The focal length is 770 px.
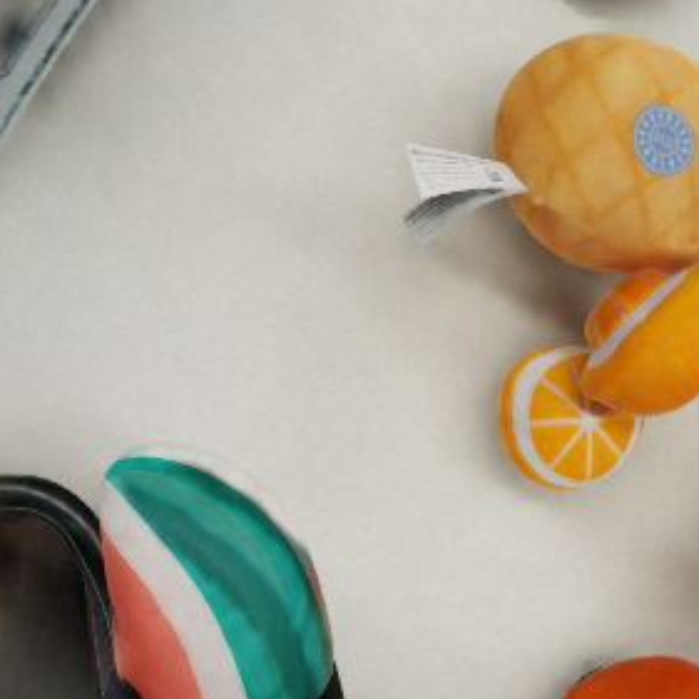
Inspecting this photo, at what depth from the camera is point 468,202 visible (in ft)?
0.731

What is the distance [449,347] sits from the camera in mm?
297

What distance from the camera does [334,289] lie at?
292 millimetres

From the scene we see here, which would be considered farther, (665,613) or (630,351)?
(665,613)

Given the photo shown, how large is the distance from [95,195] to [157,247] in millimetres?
32

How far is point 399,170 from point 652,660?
0.727ft

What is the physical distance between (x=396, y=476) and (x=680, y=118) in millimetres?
170

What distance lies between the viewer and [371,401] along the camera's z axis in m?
0.297

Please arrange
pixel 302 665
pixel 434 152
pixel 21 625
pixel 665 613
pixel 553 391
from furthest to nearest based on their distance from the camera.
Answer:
1. pixel 665 613
2. pixel 21 625
3. pixel 553 391
4. pixel 434 152
5. pixel 302 665

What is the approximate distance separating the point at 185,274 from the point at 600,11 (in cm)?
20.2

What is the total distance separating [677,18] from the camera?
11.40 inches

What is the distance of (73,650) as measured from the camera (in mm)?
298

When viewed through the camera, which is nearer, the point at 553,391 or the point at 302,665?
the point at 302,665

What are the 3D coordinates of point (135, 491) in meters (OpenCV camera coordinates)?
(-0.043, 0.029, 0.148)

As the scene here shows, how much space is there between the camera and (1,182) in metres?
0.278

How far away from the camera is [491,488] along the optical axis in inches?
11.96

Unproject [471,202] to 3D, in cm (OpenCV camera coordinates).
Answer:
(3.6, -4.3, 22.3)
